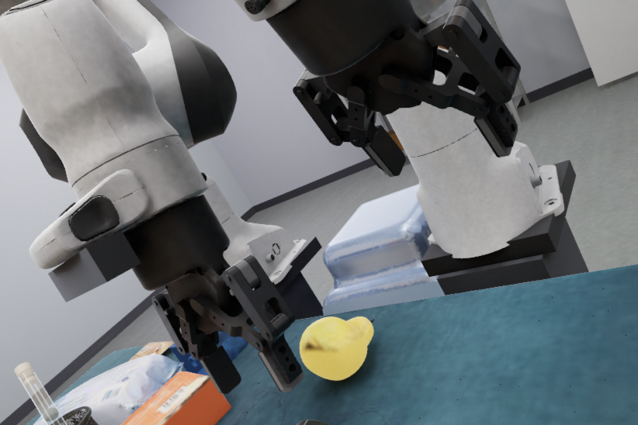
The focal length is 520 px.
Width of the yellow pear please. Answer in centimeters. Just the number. 7.5
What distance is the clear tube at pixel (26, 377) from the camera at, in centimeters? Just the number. 68.5
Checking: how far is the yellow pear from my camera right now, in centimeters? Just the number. 54.9
